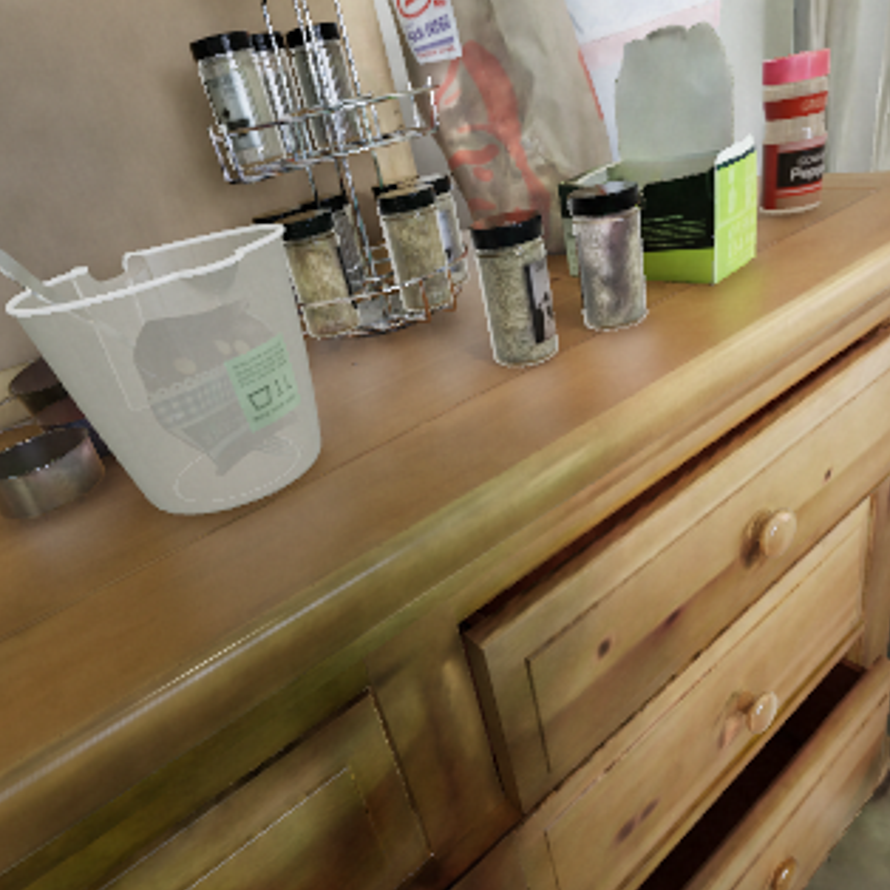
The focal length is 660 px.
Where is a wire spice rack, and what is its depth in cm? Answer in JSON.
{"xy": [372, 318], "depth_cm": 56.5}
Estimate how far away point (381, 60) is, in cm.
63.9
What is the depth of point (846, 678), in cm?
82.3
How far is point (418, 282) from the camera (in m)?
0.50
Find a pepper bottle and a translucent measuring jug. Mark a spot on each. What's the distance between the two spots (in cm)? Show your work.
Pepper bottle: pixel (803, 106), depth ≈ 57.2 cm
Translucent measuring jug: pixel (202, 375), depth ≈ 29.3 cm
Offset across the image ≈ 48.4 cm
Depth offset = 57.2 - 29.3 = 27.9 cm
Total distance = √(offset across the image² + depth offset²) = √(48.4² + 27.9²) = 55.9 cm
